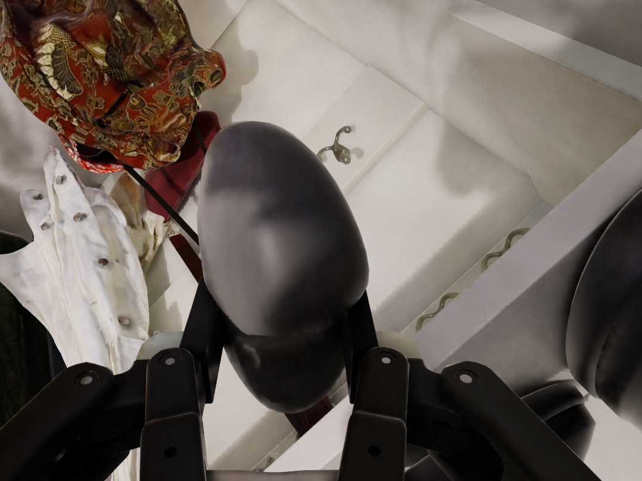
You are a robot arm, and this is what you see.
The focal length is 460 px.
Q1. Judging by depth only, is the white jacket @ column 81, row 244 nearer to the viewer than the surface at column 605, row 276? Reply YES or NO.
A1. NO

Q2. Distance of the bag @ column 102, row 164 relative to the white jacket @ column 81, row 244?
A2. ~15.9 cm

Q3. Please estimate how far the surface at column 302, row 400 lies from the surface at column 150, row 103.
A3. ~67.3 cm

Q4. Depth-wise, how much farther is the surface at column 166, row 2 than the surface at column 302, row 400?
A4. ~60.7 cm

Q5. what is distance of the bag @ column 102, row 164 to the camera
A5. ~80.6 cm

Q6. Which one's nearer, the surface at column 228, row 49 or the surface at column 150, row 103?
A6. the surface at column 150, row 103

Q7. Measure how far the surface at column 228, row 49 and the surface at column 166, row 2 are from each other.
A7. ~25.0 cm

